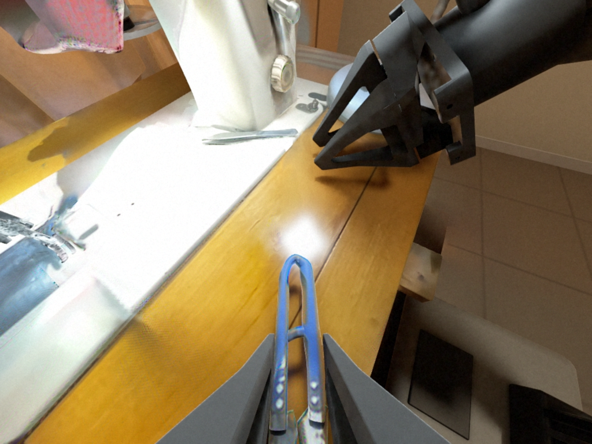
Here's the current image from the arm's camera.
Q1. Find the distance between the blue thread snips at (279,430) and the round machine dial at (281,79). (in centimeters) Round it. Number only.
A1. 26

Q2. Find the distance between the metal tweezers at (236,136) and the silver sewing machine lever at (290,7). (in centimeters) Round it. Number only.
A2. 11

Q3. Find the distance between the surface at (80,6) and the surface at (80,174). (in centimeters) Round it. Number only.
A3. 16

